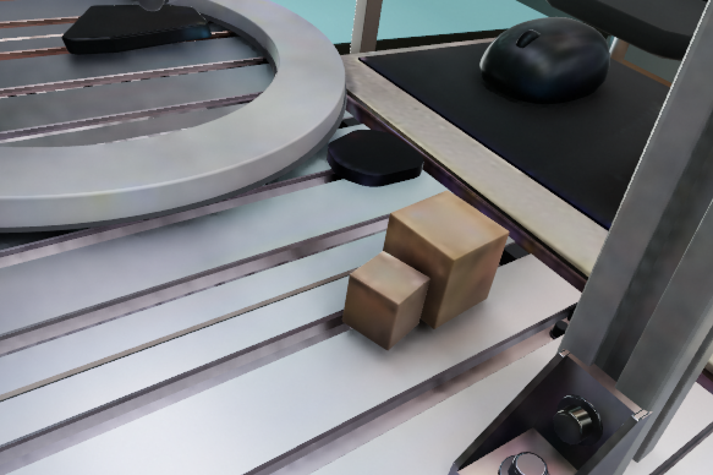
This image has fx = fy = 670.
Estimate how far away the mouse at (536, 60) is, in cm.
42.3
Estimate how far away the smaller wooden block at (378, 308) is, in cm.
22.6
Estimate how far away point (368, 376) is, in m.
0.21
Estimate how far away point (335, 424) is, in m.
0.20
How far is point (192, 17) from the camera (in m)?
0.40
